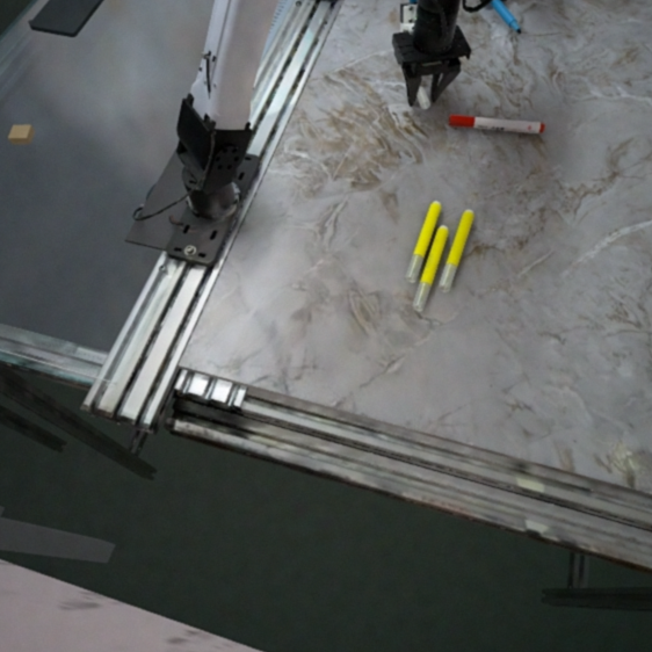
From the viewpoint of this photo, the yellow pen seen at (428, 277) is 67.1 centimeters away.
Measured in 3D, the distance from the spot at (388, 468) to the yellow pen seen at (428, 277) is 24.5 centimeters.
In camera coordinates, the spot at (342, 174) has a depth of 77.4 centimeters.
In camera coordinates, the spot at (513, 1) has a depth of 95.9 centimeters.
